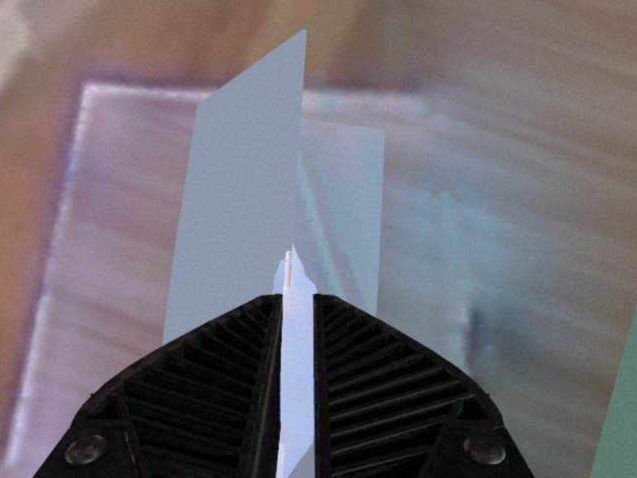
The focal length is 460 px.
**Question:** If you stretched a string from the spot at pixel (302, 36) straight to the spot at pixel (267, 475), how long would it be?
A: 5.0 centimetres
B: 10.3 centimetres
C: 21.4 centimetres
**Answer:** B: 10.3 centimetres

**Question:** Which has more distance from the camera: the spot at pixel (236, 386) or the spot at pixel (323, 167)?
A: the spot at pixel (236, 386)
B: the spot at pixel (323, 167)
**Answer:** B: the spot at pixel (323, 167)

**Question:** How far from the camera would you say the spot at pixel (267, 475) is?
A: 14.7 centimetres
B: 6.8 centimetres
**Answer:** B: 6.8 centimetres

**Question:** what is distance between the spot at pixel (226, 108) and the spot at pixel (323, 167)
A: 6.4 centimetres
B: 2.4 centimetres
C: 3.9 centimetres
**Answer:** C: 3.9 centimetres

